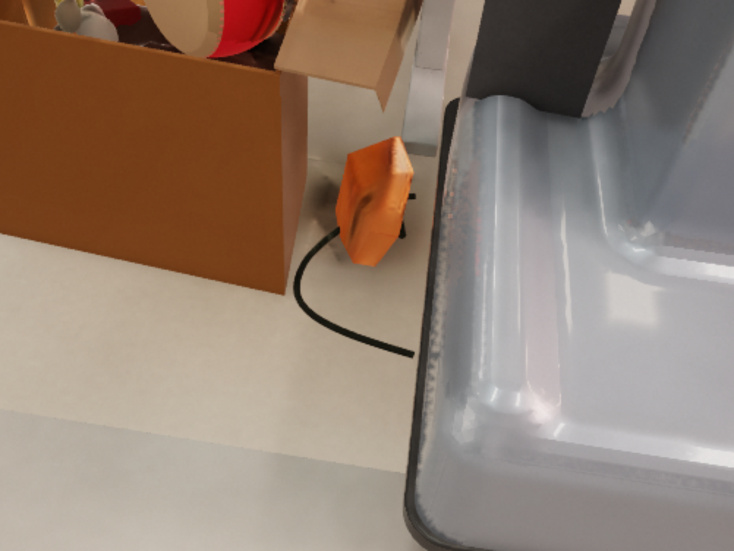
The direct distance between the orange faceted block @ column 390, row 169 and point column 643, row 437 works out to 60 cm.
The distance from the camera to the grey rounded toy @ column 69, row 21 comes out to 93 cm.
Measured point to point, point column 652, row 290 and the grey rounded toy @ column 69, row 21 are 77 cm apart.
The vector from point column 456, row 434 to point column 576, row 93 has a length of 45 cm.
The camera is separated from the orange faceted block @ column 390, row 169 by 110 cm.
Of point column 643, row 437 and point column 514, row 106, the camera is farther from point column 514, row 106.
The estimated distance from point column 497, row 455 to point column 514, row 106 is 44 cm.
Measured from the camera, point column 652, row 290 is 72 cm away.
